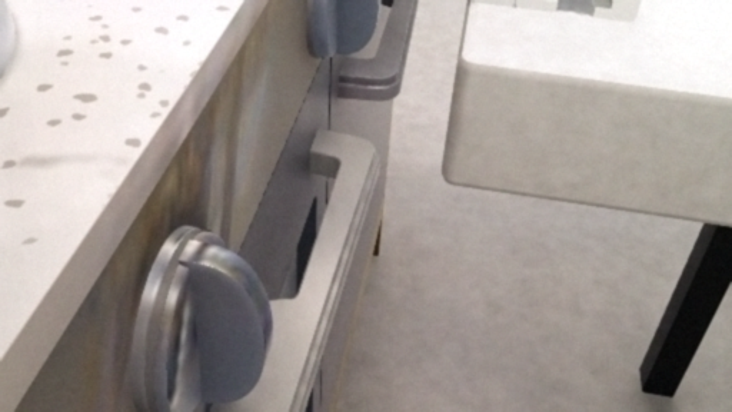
Question: The point at [406, 236] is less than 0.5 metres from camera, true? Return JSON.
Answer: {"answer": false}

Question: Next: the point at [308, 185] or the panel knob located at [209, 318], which is closer to the camera? Return JSON.
Answer: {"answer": "panel knob located at [209, 318]"}

Question: The point at [601, 298] vs the point at [55, 103]: is the first one farther from the camera? Return JSON.
Answer: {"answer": true}

